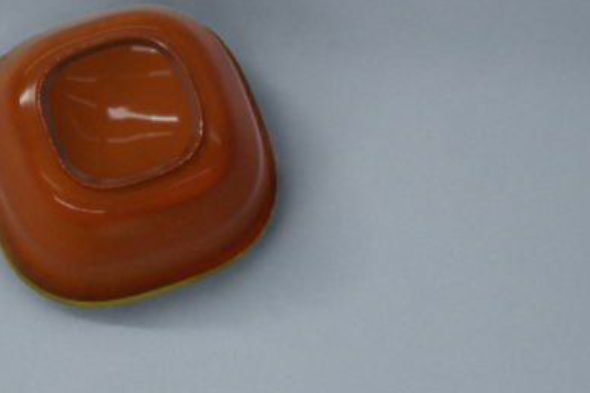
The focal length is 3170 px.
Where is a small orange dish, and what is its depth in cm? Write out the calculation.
Location: (74, 156)
Endpoints: (75, 18), (164, 287)
Span in pixels = √((164 − 75)² + (287 − 18)²) = 283 px
Actual span ≈ 9.1 cm
Depth = focal length × actual span ÷ span in pixels = 3170 × 9.1 ÷ 283 = 101.9 cm
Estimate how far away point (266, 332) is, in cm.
103.5
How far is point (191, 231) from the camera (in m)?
1.012
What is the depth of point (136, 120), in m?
1.007
